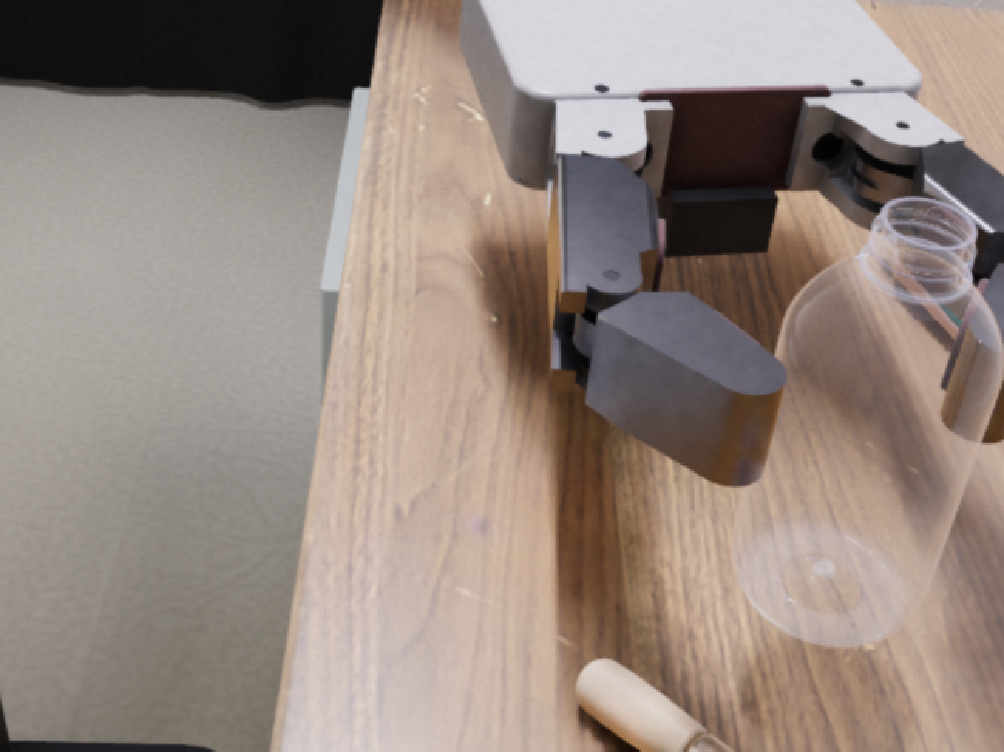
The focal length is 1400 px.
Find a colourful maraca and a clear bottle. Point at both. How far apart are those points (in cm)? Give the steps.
Colourful maraca: at (643, 728), depth ≈ 40.8 cm
Clear bottle: at (811, 547), depth ≈ 38.8 cm
Gap across the image ≈ 7.2 cm
Depth gap = 40.8 - 38.8 = 2.0 cm
Total distance = √(gap across the image² + depth gap²) = √(7.2² + 2.0²) = 7.5 cm
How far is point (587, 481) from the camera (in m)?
0.51
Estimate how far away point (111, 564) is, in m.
1.59
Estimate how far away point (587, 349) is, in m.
0.40
